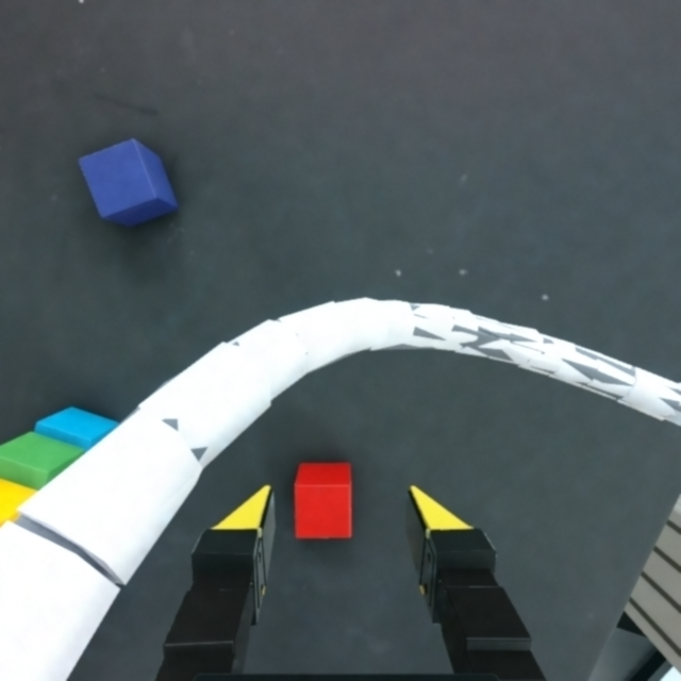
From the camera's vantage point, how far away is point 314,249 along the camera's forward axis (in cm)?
24.4

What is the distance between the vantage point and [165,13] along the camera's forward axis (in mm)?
230

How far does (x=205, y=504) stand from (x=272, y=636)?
9.6cm

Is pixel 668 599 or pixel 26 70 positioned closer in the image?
pixel 26 70

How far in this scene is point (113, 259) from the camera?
0.245 metres

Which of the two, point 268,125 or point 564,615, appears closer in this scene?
point 268,125

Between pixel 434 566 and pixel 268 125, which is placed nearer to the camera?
pixel 434 566

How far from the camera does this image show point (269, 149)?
23.8cm

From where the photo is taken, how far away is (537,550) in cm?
26.6

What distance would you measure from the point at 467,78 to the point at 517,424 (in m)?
0.196

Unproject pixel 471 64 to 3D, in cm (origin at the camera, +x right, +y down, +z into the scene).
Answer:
(7.1, -14.9, 23.2)

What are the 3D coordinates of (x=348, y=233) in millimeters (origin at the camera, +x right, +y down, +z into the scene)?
(4, -60, 243)

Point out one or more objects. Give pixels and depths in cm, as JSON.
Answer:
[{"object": "red cube", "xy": [316, 497], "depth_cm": 23.0}, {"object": "blue-violet cube", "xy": [129, 193], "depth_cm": 21.2}]

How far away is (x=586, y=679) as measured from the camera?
276mm

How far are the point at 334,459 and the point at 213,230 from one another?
150 mm

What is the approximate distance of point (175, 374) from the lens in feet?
0.830

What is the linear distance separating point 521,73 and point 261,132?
0.144 meters

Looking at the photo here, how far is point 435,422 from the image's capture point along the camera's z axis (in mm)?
256
